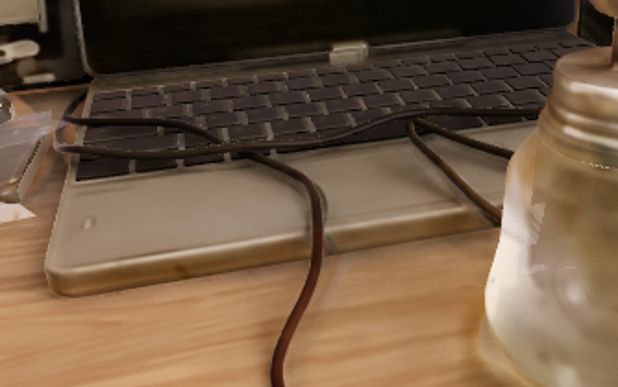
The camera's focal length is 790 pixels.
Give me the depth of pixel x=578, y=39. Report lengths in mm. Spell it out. four hundred forty-eight millimetres
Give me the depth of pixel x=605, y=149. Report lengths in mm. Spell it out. one hundred seventy-five millimetres
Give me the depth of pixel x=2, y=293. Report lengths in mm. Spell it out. two hundred seventy-seven millimetres
